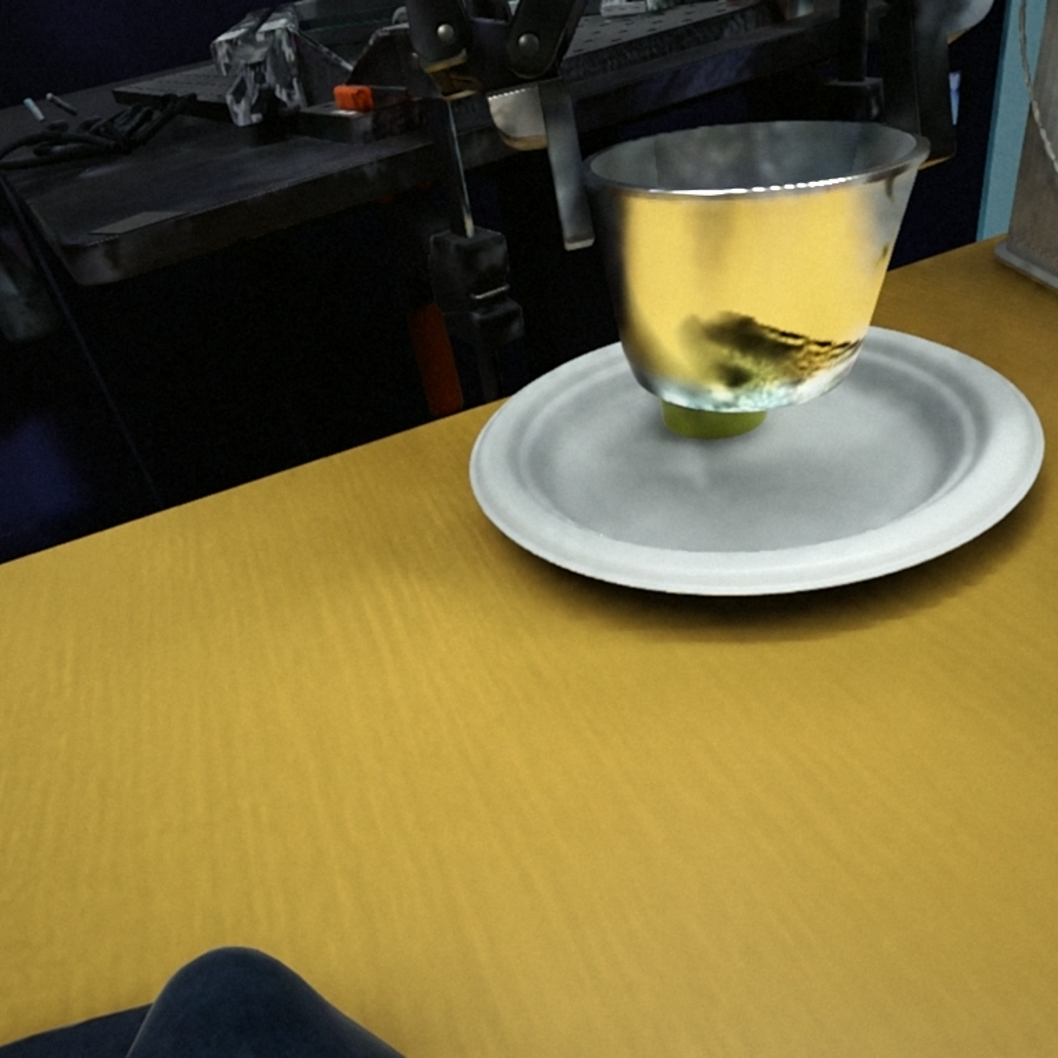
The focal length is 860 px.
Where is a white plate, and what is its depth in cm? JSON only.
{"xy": [934, 485], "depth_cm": 25.5}
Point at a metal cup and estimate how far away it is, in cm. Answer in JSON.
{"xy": [741, 241], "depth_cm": 18.3}
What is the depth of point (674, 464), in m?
0.30
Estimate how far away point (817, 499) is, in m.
0.26
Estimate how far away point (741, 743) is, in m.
0.20
